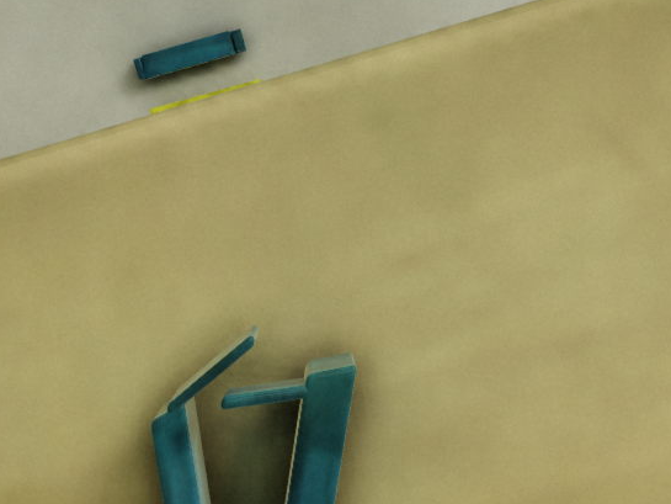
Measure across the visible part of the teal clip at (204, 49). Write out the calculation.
Physical size ≈ 6.2 cm
Edge pixels: (135, 70), (243, 39)
Size in pixels = √((243 - 135)² + (70 - 39)²) = 112 px
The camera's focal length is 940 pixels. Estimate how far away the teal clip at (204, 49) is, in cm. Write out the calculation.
Depth = focal length · physical size / size in pixels = 940 · 6.2 / 112 = 52.0 cm
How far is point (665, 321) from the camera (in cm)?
13.3
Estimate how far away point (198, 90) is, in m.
0.533
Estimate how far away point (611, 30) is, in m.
0.124
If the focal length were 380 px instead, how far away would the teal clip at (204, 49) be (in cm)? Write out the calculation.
Depth = focal length · physical size / size in pixels = 380 · 6.2 / 112 = 21.0 cm
